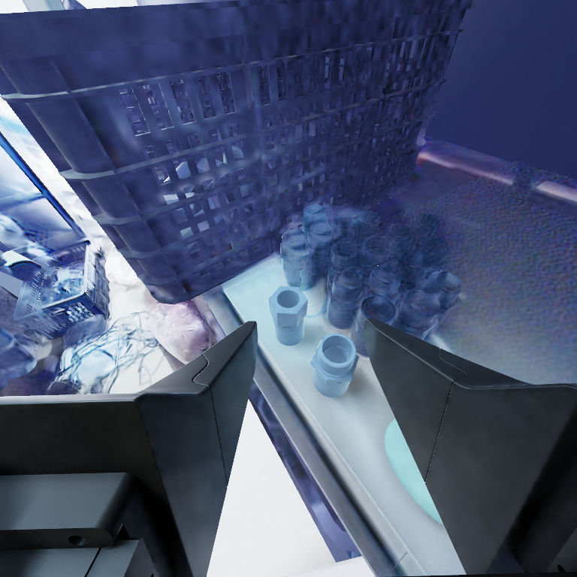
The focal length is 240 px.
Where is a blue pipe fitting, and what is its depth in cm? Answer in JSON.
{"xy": [339, 351], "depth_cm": 19.3}
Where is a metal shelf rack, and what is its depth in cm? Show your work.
Pixel: (327, 466)
Opposite edges: (313, 477), (340, 457)
Apparent size = √((340 - 313)² + (477 - 457)²) = 34 px
Real size ≈ 2.5 cm
Depth = focal length × real size / apparent size = 240 × 2.5 / 34 = 17.6 cm
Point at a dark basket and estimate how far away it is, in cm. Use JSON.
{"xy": [104, 147], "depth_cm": 16.2}
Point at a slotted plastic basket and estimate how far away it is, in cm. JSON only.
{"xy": [63, 292], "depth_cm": 107.1}
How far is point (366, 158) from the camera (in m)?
0.309
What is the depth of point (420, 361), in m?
0.068
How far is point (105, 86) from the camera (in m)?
0.143
